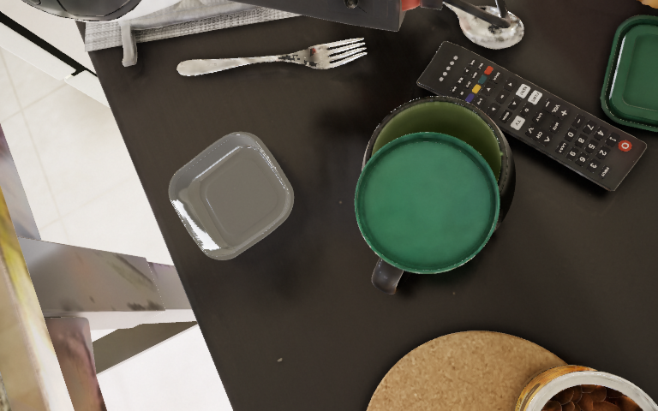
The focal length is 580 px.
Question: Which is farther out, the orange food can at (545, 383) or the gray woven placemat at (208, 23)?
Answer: The gray woven placemat.

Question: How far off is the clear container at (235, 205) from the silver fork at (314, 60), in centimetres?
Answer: Approx. 14.4 cm.

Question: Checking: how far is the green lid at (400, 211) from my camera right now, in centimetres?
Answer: Approx. 36.0 cm.

